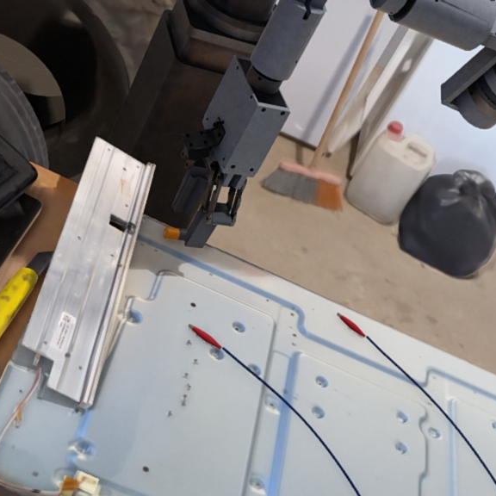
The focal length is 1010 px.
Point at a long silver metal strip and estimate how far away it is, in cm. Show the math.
Pixel: (84, 269)
Edge pixels: (50, 262), (124, 281)
Span in pixels = √((124 − 50)² + (281 − 262)²) = 76 px
True span ≈ 8.6 cm
Distance = focal length × true span / span in pixels = 1010 × 8.6 / 76 = 114.3 cm
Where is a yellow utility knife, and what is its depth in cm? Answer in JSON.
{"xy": [16, 294], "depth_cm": 105.7}
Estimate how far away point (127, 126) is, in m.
1.517
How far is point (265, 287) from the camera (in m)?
1.211
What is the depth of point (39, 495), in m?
0.879
